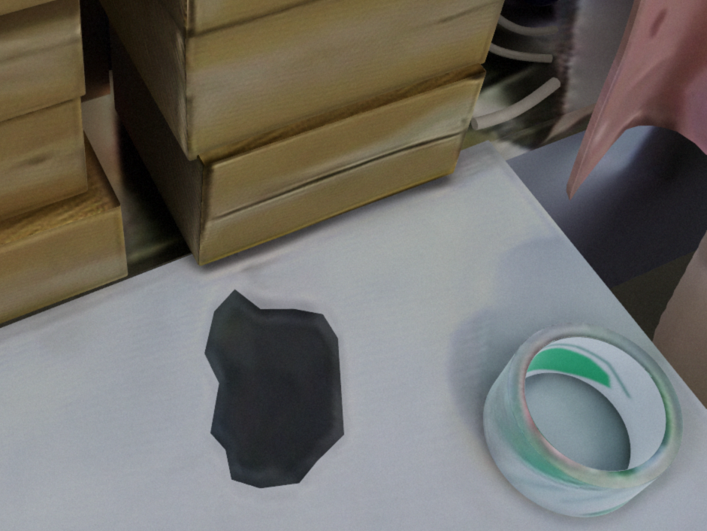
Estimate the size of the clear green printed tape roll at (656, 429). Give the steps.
True size ≈ 10.3 cm
Edge pixels: (505, 477), (653, 359)
Size in pixels = √((653 - 505)² + (477 - 359)²) = 189 px
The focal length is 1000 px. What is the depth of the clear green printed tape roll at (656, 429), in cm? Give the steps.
Depth = focal length · true size / size in pixels = 1000 · 10.3 / 189 = 54.5 cm
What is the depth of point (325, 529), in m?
0.52
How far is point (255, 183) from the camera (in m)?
0.56
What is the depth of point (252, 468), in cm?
53.9
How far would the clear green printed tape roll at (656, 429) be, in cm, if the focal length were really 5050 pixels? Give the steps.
Depth = focal length · true size / size in pixels = 5050 · 10.3 / 189 = 275.2 cm
